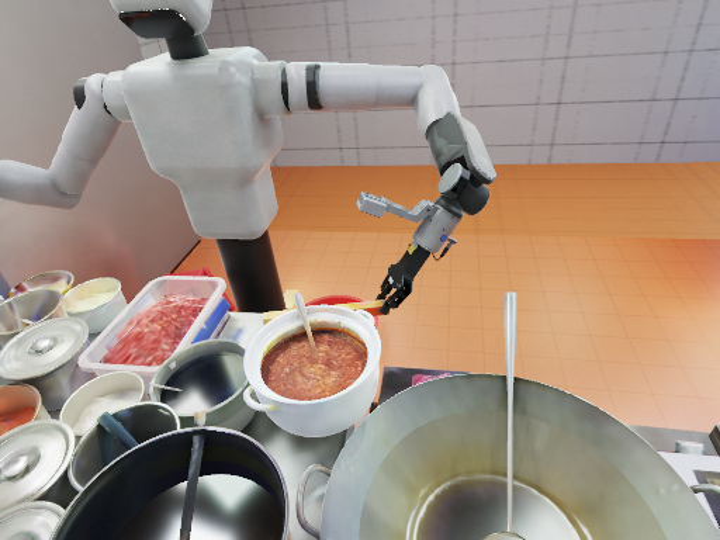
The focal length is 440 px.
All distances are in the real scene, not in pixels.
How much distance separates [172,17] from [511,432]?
0.841 meters

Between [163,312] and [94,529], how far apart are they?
38.8cm

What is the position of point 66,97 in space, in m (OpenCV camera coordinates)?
(-1.199, -0.704, 1.807)

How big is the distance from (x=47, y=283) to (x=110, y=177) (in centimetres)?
118.1

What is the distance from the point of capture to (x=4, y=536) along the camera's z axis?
48.8 centimetres

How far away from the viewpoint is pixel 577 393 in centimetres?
166.2

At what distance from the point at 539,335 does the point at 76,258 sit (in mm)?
2014

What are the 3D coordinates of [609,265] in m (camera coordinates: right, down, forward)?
(1.297, -0.026, 2.295)

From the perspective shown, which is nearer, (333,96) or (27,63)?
(333,96)

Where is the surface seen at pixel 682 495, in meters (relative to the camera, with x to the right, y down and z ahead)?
(0.393, 0.275, 0.538)

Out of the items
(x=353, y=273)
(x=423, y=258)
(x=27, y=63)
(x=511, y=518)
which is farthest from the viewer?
(x=353, y=273)

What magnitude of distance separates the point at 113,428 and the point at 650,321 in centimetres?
209.0

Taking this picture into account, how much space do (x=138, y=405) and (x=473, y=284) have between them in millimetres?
1858

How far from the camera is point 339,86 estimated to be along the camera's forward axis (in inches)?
33.11

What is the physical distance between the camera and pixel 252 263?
3.531 ft

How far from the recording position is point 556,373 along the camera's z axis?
5.729 feet

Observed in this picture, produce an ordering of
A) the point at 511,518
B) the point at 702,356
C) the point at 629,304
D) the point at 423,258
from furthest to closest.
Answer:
1. the point at 629,304
2. the point at 702,356
3. the point at 423,258
4. the point at 511,518

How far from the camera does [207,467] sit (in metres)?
0.561

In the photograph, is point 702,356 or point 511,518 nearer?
point 511,518

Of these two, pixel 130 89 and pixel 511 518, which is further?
pixel 130 89

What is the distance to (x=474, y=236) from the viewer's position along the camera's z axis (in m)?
2.633

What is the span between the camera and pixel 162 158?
897mm

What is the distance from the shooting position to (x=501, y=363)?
1811 millimetres
